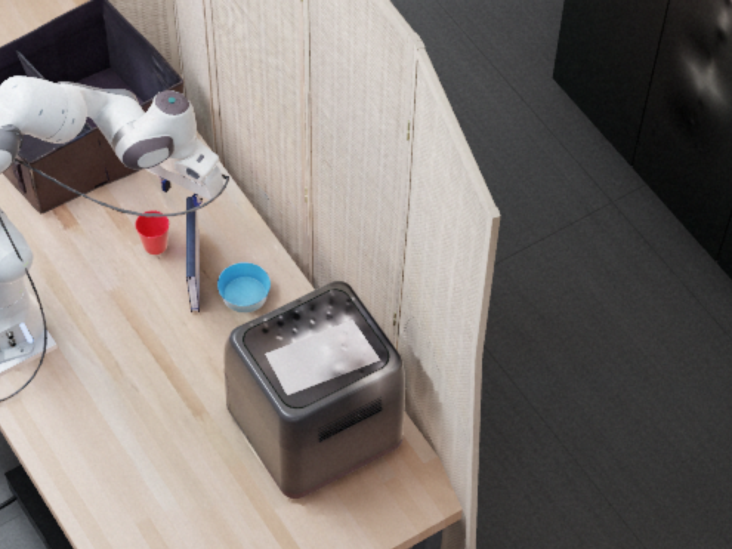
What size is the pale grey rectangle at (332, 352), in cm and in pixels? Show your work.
Physical span ≈ 19.7 cm
Edges: (276, 374), (366, 339)
Span in the image = √((366 − 276)² + (374 − 339)²) = 97 px
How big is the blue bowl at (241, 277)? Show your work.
Physical span ≈ 11.8 cm
Edges: (217, 287), (270, 287)
Span in the image = 270 − 217 = 53 px
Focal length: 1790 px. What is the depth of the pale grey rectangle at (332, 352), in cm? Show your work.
Distance from the camera = focal length × physical span ÷ span in the image = 1790 × 19.7 ÷ 97 = 363.5 cm
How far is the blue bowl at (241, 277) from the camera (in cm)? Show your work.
Distance from the camera = focal length × physical span ÷ span in the image = 1790 × 11.8 ÷ 53 = 398.5 cm
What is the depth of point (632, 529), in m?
4.696
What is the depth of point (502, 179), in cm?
523.6
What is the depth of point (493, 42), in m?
5.492
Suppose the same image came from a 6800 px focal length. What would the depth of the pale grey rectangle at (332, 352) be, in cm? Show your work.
Distance from the camera = focal length × physical span ÷ span in the image = 6800 × 19.7 ÷ 97 = 1381.0 cm
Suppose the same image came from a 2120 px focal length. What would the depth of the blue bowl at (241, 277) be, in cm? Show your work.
Distance from the camera = focal length × physical span ÷ span in the image = 2120 × 11.8 ÷ 53 = 472.0 cm
